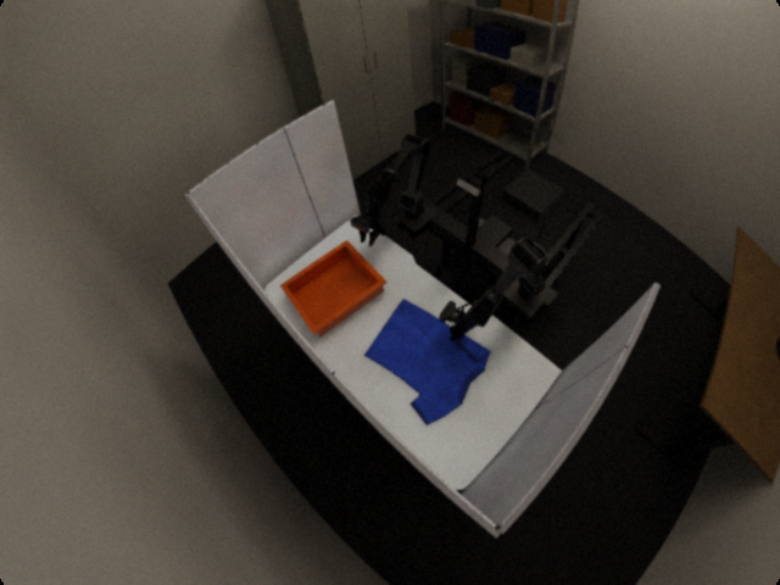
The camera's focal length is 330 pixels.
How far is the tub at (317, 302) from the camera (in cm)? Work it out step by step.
Physical size ~ 35.0 cm
Edge pixels: (298, 312), (368, 262)
Size in the image = sqrt((368 - 298)**2 + (312 - 262)**2) = 86 px
Depth = focal length * physical size / size in the image = 330 * 35.0 / 86 = 134.3 cm
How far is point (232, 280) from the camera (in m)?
2.411
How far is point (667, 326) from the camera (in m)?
1.852
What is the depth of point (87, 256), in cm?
116.4
